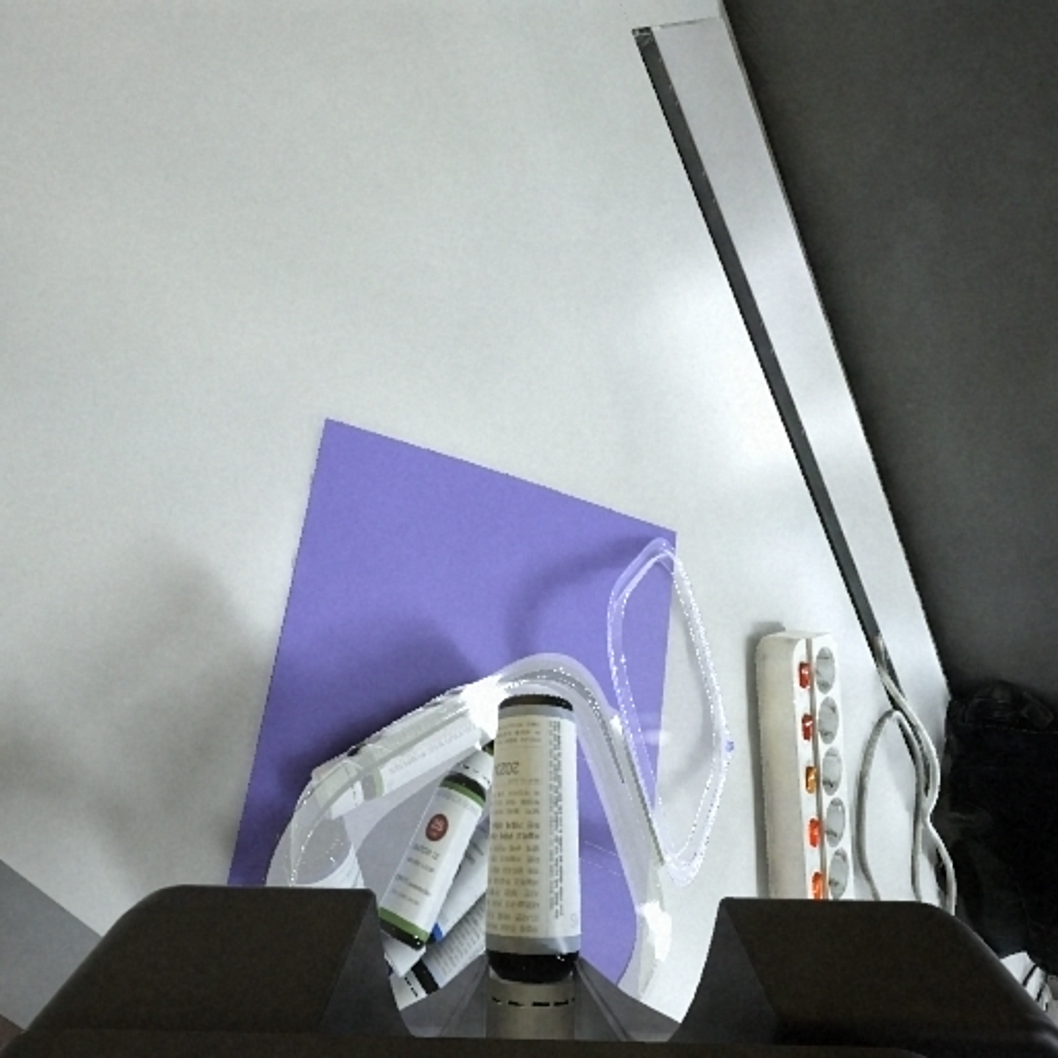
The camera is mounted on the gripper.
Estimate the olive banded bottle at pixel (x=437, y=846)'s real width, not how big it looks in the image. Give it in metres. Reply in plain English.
Best guess: 0.024 meters.
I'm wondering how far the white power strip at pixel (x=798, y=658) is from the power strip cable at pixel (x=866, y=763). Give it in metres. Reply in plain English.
I get 0.244 meters.
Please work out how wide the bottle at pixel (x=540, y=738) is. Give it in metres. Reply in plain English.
It's about 0.023 meters across.
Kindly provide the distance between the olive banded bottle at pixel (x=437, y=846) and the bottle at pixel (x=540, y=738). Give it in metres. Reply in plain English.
That's roughly 0.121 meters.
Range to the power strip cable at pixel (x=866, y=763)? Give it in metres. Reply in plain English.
The camera is 0.563 meters from the power strip cable at pixel (x=866, y=763).
